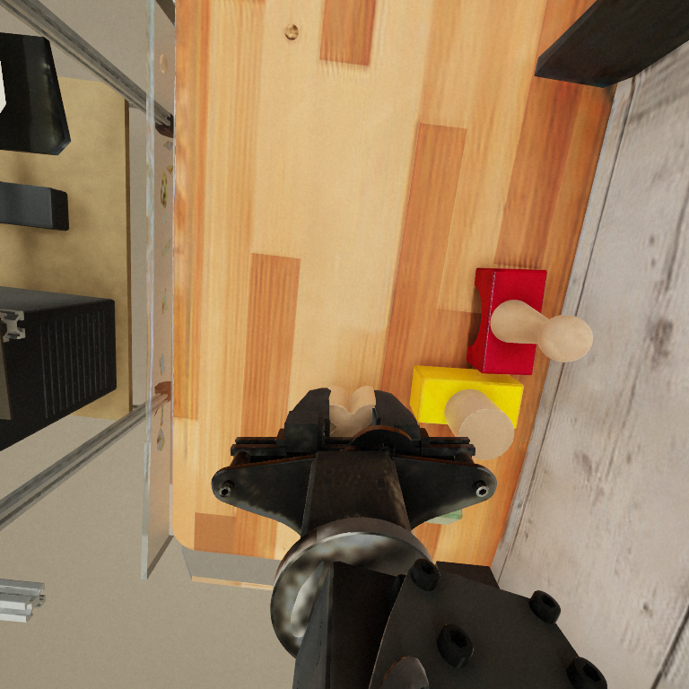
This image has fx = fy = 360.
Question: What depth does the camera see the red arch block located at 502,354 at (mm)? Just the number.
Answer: 206

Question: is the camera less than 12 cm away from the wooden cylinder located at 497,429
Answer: no

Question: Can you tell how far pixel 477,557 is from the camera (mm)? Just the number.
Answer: 271

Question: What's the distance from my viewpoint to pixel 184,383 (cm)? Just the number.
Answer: 24.3

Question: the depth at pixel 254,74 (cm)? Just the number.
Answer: 20.2

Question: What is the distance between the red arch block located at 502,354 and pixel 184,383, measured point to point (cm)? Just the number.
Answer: 20.4

